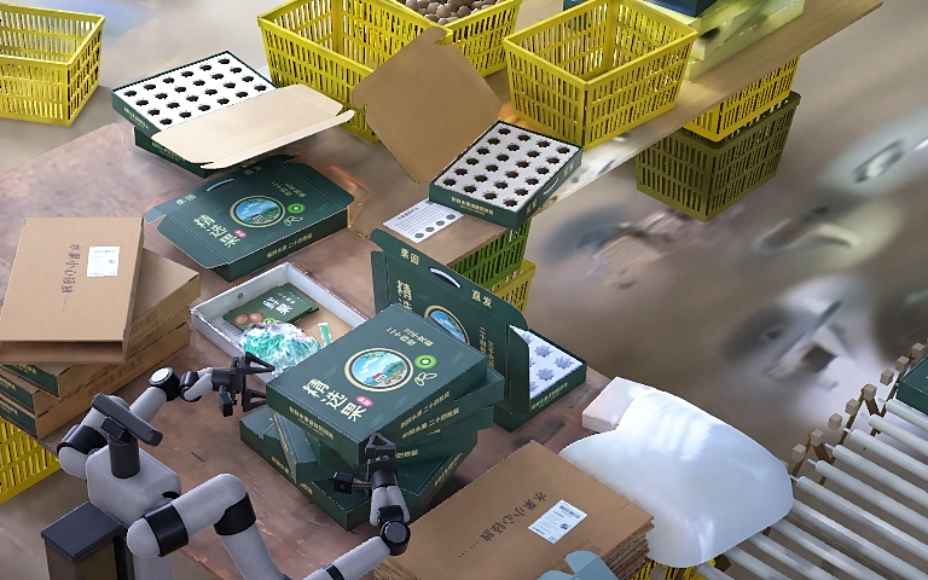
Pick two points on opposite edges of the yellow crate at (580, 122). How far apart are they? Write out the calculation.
Physical size ≈ 64.5 cm
Opposite edges: (512, 108), (695, 29)
Size in pixels = √((695 - 512)² + (108 - 29)²) = 199 px
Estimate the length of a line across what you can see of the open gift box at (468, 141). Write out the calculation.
Physical size ≈ 65.9 cm
Opposite edges: (378, 66), (542, 204)
Size in pixels = √((542 - 378)² + (204 - 66)²) = 214 px
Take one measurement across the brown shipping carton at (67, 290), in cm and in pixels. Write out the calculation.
Physical size ≈ 32.4 cm
Opposite edges: (7, 290), (136, 290)
Size in pixels = 136 - 7 = 129 px
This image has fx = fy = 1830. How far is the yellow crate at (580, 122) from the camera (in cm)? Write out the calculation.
Depth = focal length × physical size / size in pixels = 1830 × 64.5 / 199 = 593.1 cm
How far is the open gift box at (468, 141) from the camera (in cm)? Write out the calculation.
Depth = focal length × physical size / size in pixels = 1830 × 65.9 / 214 = 563.5 cm
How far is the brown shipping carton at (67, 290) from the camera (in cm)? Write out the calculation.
Depth = focal length × physical size / size in pixels = 1830 × 32.4 / 129 = 459.6 cm
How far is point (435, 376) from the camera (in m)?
4.295
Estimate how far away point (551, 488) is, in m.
4.355
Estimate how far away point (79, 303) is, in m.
4.617
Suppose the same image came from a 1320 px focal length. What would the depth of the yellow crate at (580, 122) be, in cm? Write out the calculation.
Depth = focal length × physical size / size in pixels = 1320 × 64.5 / 199 = 427.8 cm
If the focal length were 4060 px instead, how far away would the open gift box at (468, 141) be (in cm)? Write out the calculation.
Depth = focal length × physical size / size in pixels = 4060 × 65.9 / 214 = 1250.3 cm
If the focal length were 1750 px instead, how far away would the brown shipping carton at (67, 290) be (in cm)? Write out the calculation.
Depth = focal length × physical size / size in pixels = 1750 × 32.4 / 129 = 439.5 cm
